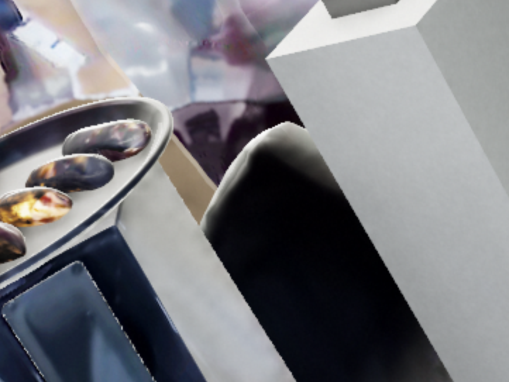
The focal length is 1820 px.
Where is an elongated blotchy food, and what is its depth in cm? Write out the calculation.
Location: (47, 174)
Edge pixels: (67, 156), (71, 192)
Span in the image = sqrt((71 - 67)^2 + (192 - 156)^2) = 36 px
True span ≈ 2.6 cm
Depth = focal length * true span / span in the image = 1820 * 2.6 / 36 = 131.4 cm
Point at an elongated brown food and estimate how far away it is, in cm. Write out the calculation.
Location: (26, 203)
Edge pixels: (33, 187), (33, 226)
Span in the image = 226 - 187 = 39 px
True span ≈ 2.7 cm
Depth = focal length * true span / span in the image = 1820 * 2.7 / 39 = 126.0 cm
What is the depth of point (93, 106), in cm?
139.2
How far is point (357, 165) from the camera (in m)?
1.334
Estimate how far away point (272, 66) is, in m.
1.317
